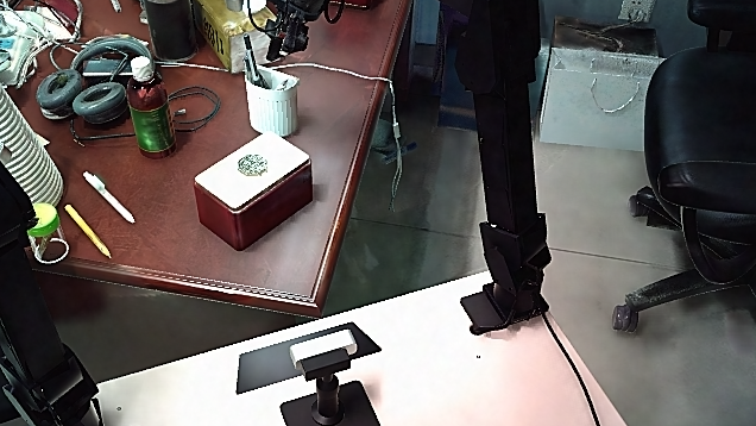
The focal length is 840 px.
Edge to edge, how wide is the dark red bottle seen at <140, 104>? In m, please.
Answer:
0.06 metres
